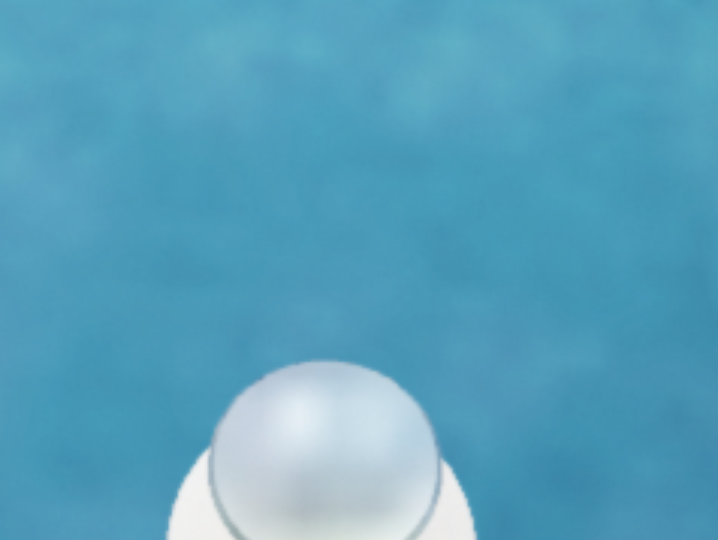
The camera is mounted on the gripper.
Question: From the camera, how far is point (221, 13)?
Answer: approx. 342 mm

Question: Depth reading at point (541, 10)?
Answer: approx. 345 mm

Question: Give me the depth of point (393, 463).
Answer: approx. 164 mm

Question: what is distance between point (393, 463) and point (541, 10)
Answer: approx. 200 mm

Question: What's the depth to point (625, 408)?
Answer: approx. 299 mm

